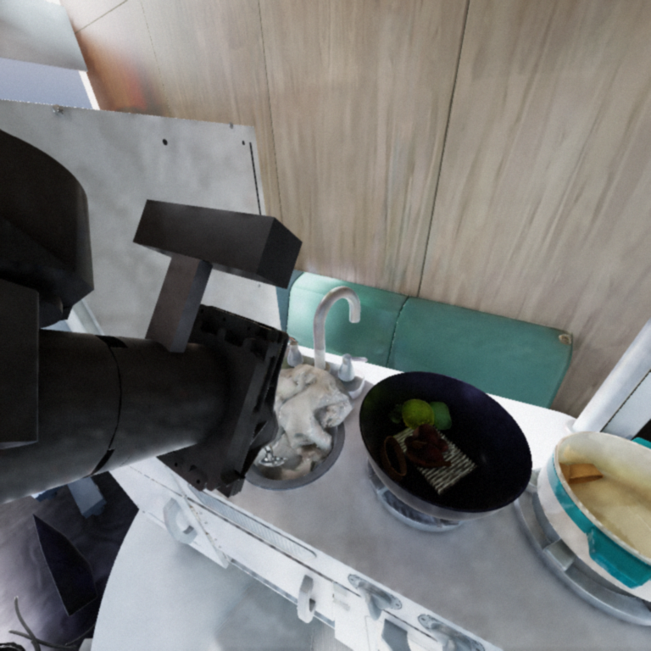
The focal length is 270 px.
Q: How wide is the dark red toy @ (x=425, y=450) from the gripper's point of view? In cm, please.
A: ~4.6 cm
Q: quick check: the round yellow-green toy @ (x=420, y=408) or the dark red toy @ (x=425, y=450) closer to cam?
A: the dark red toy
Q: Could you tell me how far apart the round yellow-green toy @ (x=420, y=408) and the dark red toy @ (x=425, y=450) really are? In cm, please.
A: ~5.9 cm
